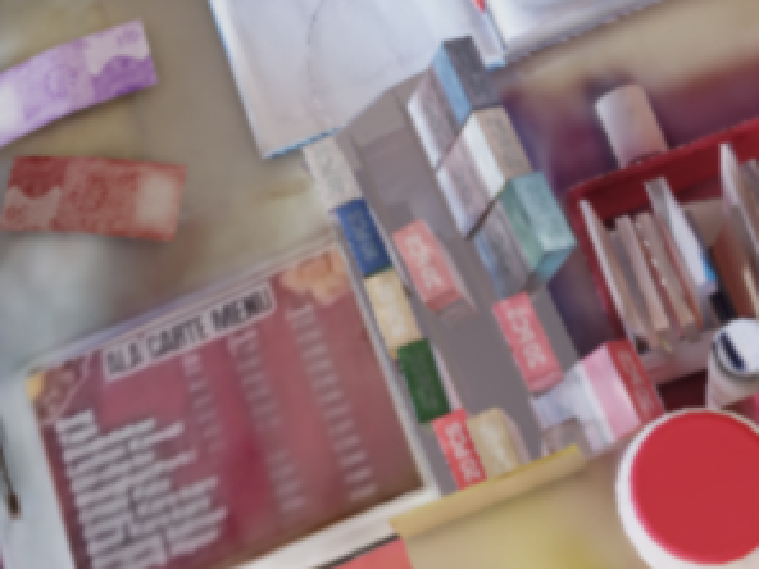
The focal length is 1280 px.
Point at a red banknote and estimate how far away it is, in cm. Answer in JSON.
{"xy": [142, 203], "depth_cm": 104.4}
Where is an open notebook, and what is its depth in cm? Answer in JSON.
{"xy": [403, 11], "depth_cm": 104.2}
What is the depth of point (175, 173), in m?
1.050
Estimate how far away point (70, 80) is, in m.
1.089
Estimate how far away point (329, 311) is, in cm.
98.4
